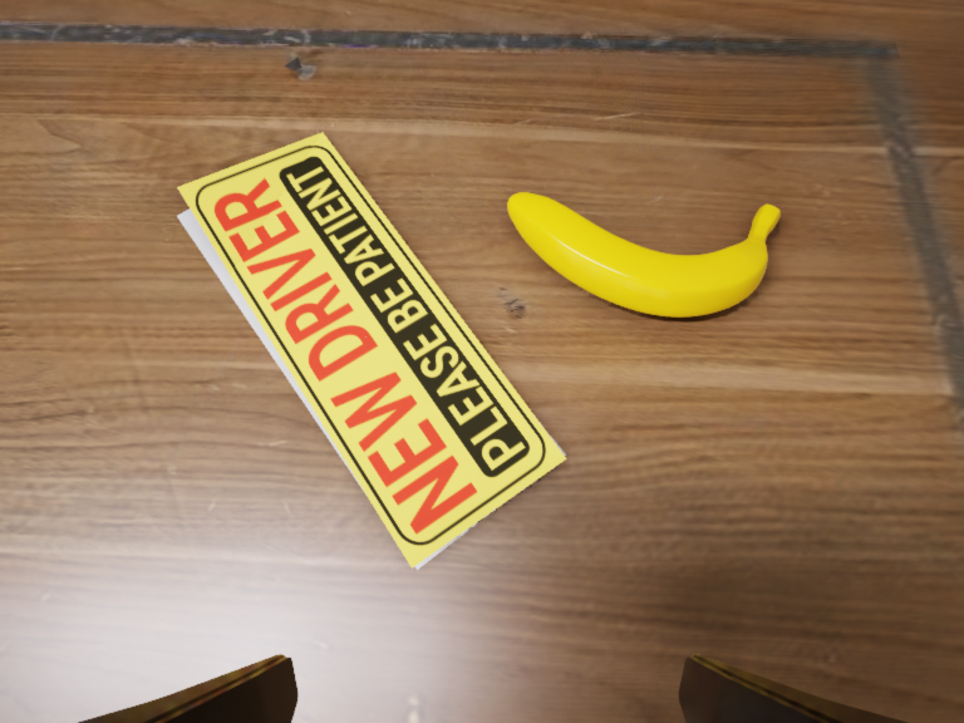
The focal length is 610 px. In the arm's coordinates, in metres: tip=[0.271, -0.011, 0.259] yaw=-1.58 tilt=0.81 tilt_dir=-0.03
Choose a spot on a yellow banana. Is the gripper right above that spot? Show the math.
Yellow banana: pixel (644, 273)
Where the gripper would land: (476, 626)
Error right in the image ≈ 0.093 m
Error up in the image ≈ 0.182 m
Image right, in the arm's axes = (cos(yaw), sin(yaw)) = (cos(-1.58), sin(-1.58)) = (-0.009, -1.000)
Image up, in the arm's axes = (-sin(yaw), cos(yaw)) = (1.000, -0.009)
Move = error right * image right + error up * image up = 0.093 * (-0.009, -1.000) + 0.182 * (1.000, -0.009) = (0.181, -0.095) m
New position = tip + move = (0.271, -0.011) + (0.181, -0.095) = (0.452, -0.106) m
Length of the move = sqrt(0.181^2 + (-0.095)^2) = 0.204 m
Lined up (within 0.02 m)? 0.204 >= 0.02, so no
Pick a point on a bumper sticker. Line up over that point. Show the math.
Bumper sticker: pixel (318, 247)
Where the gripper would land: (476, 626)
Error right in the image ≈ -0.098 m
Error up in the image ≈ 0.216 m
Image right, in the arm's axes = (cos(yaw), sin(yaw)) = (cos(-1.58), sin(-1.58)) = (-0.009, -1.000)
Image up, in the arm's axes = (-sin(yaw), cos(yaw)) = (1.000, -0.009)
Move = error right * image right + error up * image up = -0.098 * (-0.009, -1.000) + 0.216 * (1.000, -0.009) = (0.217, 0.096) m
New position = tip + move = (0.271, -0.011) + (0.217, 0.096) = (0.488, 0.085) m
Length of the move = sqrt(0.217^2 + 0.096^2) = 0.237 m
Already lined up (within 0.02 m)? 0.237 >= 0.02, so no
